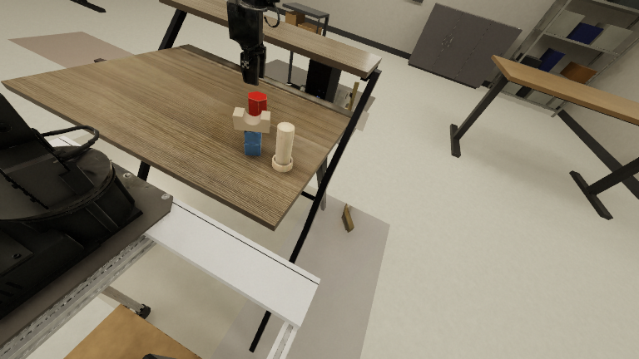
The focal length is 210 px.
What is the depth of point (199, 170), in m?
0.367
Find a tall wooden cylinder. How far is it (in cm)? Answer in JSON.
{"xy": [283, 135], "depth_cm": 35.0}
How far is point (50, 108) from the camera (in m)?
0.398
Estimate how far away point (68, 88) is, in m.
0.444
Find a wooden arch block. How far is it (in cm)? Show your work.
Position in the image: (256, 125)
Edges: (233, 118), (270, 122)
Apparent size = sqrt((270 - 233)^2 + (122 - 118)^2) = 37 px
True size: about 6.2 cm
Depth = focal length * true size / apparent size = 210 * 6.2 / 37 = 35.2 cm
